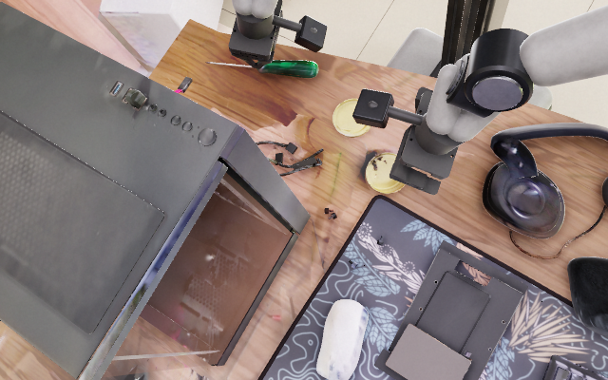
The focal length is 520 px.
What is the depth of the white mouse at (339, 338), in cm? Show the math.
True span ~ 5.8 cm
Opposite edges: (323, 335), (361, 344)
Span in pixels = sqrt((361 - 323)**2 + (344 - 335)**2) = 39 px
Distance from the camera = focal length * true span / span in pixels = 520 * 5.8 / 39 = 77.3 cm
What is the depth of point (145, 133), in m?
0.52
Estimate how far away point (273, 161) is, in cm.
86.3
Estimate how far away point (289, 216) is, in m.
0.75
